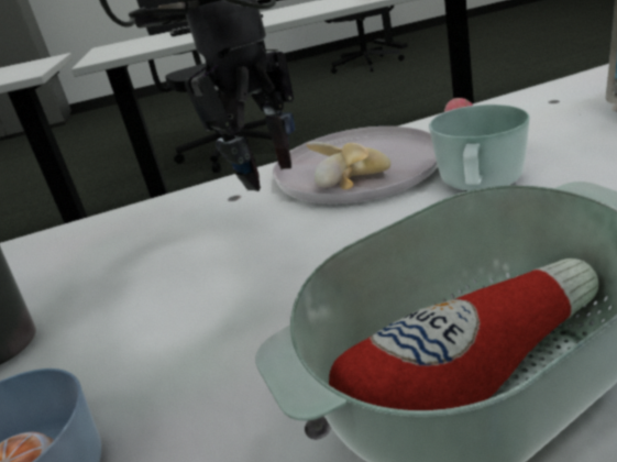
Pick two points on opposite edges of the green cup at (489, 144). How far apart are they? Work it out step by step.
Actual size ≈ 11.6 cm
Edges: (434, 152), (527, 140)
Size in pixels = √((527 - 434)² + (152 - 140)²) = 94 px
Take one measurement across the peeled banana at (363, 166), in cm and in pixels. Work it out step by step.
Actual size ≈ 10.3 cm
Edges: (318, 165), (389, 167)
Size in pixels = √((389 - 318)² + (167 - 165)²) = 71 px
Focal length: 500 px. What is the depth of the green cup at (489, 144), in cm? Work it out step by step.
Distance from the camera = focal length · actual size / size in pixels = 500 · 11.6 / 94 = 61.7 cm
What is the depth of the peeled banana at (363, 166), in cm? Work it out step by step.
Distance from the camera = focal length · actual size / size in pixels = 500 · 10.3 / 71 = 72.5 cm
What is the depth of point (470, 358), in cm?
30.8
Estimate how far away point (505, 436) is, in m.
0.26
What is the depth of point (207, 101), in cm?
49.0
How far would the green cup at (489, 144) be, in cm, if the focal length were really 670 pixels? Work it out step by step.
Distance from the camera = focal length · actual size / size in pixels = 670 · 11.6 / 94 = 82.7 cm
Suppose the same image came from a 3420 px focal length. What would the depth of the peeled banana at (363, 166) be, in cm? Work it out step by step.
Distance from the camera = focal length · actual size / size in pixels = 3420 · 10.3 / 71 = 496.1 cm
